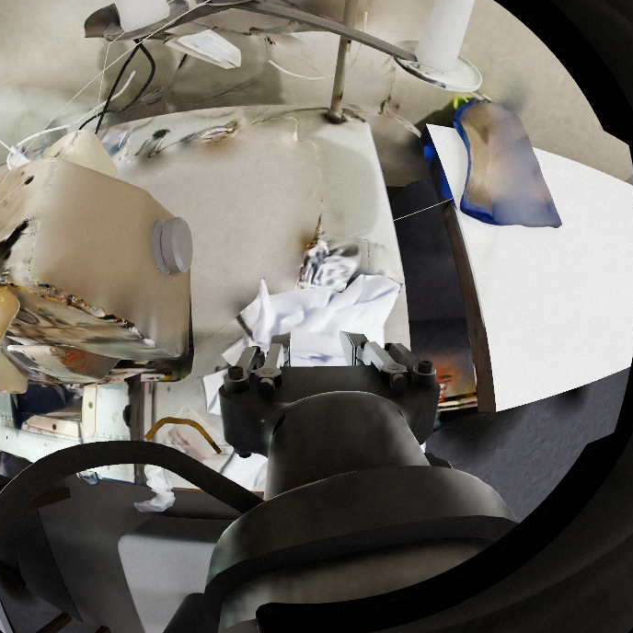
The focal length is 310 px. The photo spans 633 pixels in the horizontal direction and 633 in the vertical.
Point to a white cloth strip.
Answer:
(164, 489)

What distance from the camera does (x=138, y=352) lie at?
9.89 inches

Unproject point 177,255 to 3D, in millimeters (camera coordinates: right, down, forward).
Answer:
(-118, -51, 244)

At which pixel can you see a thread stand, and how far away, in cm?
(101, 19), 17.7 cm

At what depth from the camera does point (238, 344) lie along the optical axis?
1.017 feet

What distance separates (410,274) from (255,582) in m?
0.760

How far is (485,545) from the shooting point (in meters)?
0.038

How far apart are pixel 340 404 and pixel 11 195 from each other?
254mm

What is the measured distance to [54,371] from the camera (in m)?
0.227

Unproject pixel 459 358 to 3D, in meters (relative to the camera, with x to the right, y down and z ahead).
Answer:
(0.513, 0.154, 1.042)

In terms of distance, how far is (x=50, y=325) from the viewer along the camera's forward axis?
0.598 feet

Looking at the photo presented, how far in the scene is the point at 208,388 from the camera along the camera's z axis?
0.297m

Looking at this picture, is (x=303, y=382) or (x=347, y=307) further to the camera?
(x=347, y=307)

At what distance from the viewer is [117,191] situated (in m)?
0.200

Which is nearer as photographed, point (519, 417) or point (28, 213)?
point (28, 213)

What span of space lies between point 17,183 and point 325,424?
257mm

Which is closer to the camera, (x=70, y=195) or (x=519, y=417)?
(x=70, y=195)

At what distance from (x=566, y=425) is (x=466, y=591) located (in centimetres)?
151.1

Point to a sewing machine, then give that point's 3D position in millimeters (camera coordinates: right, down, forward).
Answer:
[70,262], at (-160, -33, 158)

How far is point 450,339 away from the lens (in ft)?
3.475
